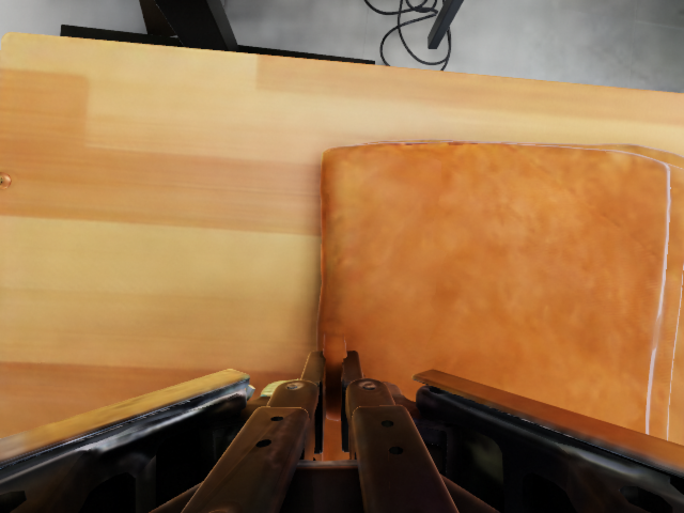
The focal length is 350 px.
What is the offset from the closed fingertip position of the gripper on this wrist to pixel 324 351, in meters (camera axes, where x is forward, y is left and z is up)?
(-0.008, 0.004, 0.011)

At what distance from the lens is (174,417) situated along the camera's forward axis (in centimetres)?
7.7

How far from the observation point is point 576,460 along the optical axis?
0.198 ft

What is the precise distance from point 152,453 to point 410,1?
2.992 ft

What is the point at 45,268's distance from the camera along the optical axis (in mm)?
144

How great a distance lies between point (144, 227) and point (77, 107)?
0.057m

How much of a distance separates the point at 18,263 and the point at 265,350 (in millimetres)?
108

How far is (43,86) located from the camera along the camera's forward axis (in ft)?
0.473

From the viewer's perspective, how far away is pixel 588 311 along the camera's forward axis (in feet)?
0.491

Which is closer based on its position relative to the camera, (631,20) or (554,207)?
(554,207)

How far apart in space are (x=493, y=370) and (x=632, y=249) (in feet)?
0.267

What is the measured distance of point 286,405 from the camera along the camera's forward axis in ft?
0.277

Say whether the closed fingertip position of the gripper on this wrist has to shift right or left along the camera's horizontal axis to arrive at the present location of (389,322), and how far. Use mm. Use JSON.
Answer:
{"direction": "right", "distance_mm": 23}

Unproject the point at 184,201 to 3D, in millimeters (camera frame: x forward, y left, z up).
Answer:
(147, 67, 23)

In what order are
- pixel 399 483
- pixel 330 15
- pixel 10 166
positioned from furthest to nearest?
pixel 330 15, pixel 10 166, pixel 399 483

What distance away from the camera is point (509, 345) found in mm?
148

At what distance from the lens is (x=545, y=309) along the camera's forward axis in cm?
14.9

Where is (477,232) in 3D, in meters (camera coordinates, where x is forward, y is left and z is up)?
(0.147, -0.058, 0.010)

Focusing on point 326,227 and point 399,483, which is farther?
point 326,227

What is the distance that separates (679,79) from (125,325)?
1.149 m

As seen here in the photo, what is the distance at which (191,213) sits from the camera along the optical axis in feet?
0.484

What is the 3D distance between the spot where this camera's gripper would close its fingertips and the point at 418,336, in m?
0.038

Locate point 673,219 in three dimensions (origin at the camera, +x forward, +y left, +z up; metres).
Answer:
(0.154, -0.148, 0.016)

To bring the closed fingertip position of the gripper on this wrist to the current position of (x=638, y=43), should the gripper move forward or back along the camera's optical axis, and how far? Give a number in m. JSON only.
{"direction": "forward", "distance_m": 0.635}

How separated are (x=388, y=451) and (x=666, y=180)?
17.9cm

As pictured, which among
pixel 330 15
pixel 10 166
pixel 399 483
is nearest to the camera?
pixel 399 483
